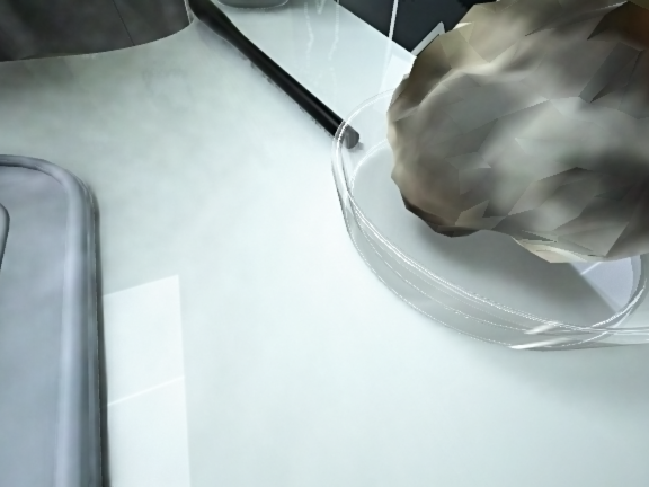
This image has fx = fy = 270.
Question: Range to the lumpy grey-brown mass at [579, 155]? (in millimeters)
Answer: ~42 millimetres

Question: What distance is there between the lumpy grey-brown mass at [579, 155] and pixel [214, 106]? (in millimeters)
Answer: ~146 millimetres

Question: Estimate how far from the lens pixel [43, 249] is. (in millimeters)
Answer: ~81 millimetres

Question: How much distance lies between pixel [294, 198] and pixel [194, 381], point to point? (in millimeters)
Answer: ~62 millimetres

